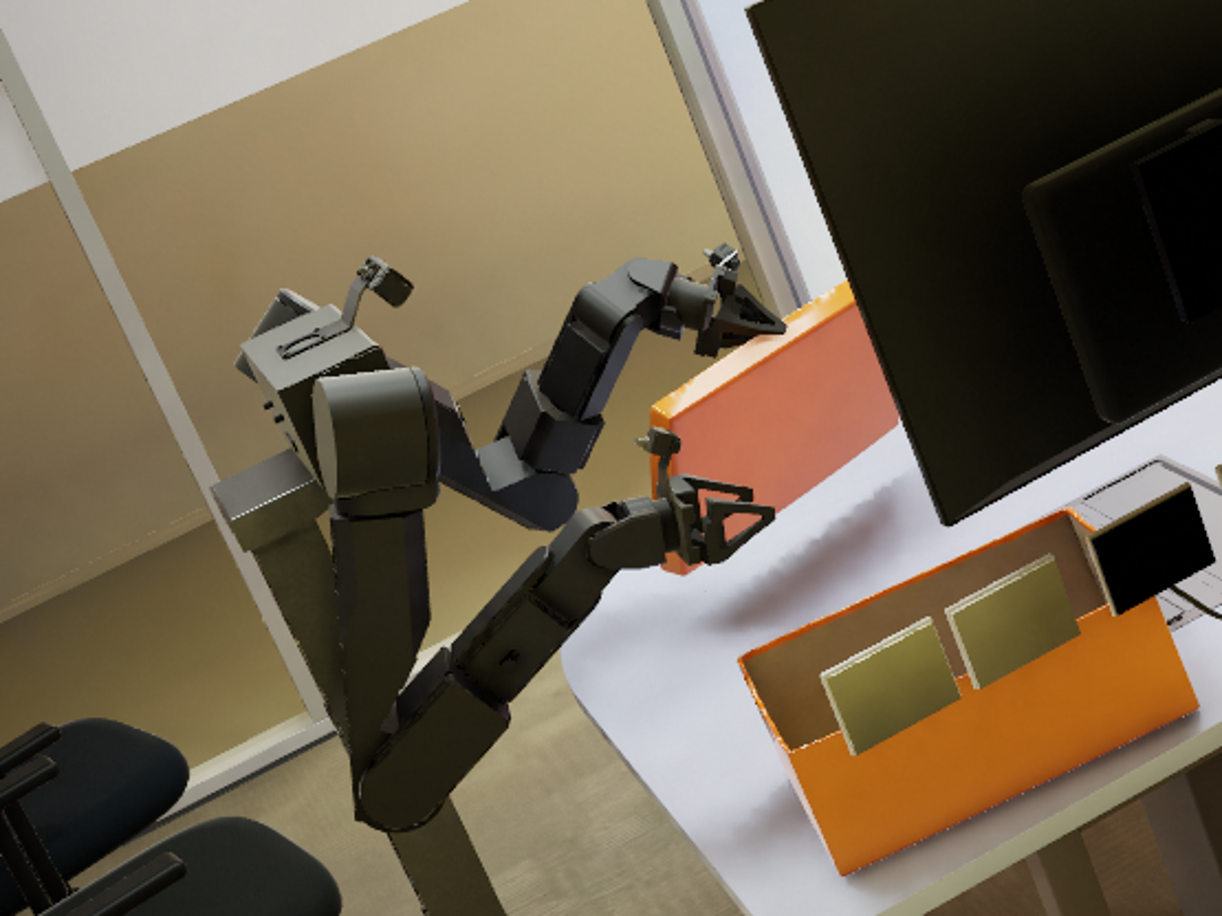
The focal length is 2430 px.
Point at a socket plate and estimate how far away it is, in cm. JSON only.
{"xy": [1016, 606], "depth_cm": 222.8}
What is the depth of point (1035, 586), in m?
2.232
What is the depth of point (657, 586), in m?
3.158
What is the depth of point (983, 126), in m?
2.216
